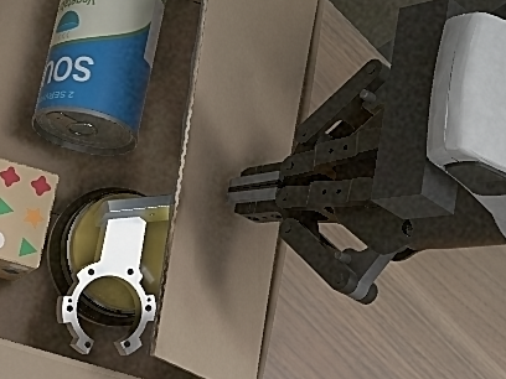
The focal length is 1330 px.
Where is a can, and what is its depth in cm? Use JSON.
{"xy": [92, 19], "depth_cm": 79.7}
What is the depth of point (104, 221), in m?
0.786
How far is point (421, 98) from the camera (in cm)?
55.8
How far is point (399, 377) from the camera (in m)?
0.897
